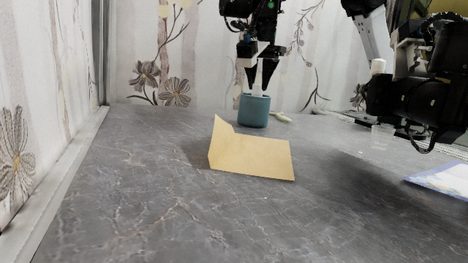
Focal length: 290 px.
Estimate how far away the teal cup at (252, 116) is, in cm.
67.1
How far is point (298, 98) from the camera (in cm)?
108.2
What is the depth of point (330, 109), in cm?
113.8
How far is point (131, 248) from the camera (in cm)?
21.1
